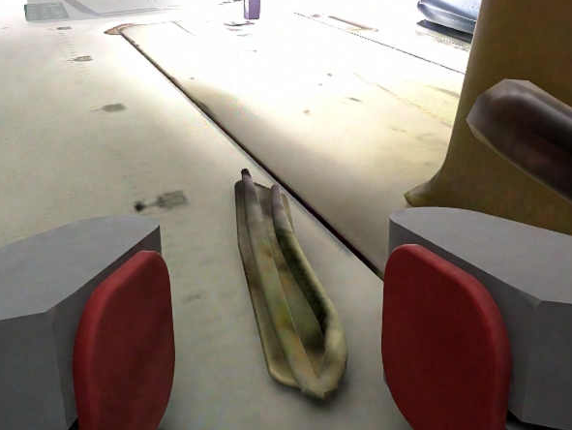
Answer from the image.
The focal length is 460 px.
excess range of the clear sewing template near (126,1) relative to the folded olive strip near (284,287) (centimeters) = 32.8
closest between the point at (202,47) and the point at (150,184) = point at (150,184)
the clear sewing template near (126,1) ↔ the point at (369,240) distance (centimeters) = 42.8
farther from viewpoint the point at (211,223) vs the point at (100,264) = point at (211,223)
